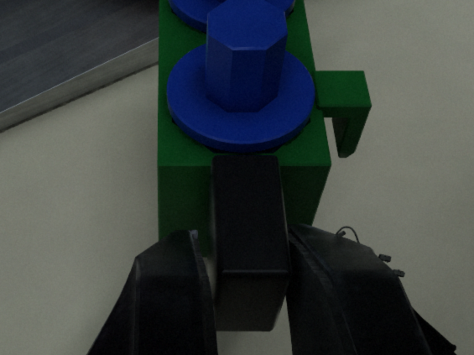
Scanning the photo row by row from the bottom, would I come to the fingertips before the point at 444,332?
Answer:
no
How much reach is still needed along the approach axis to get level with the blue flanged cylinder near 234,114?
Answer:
0.006 meters
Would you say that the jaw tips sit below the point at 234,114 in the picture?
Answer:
yes
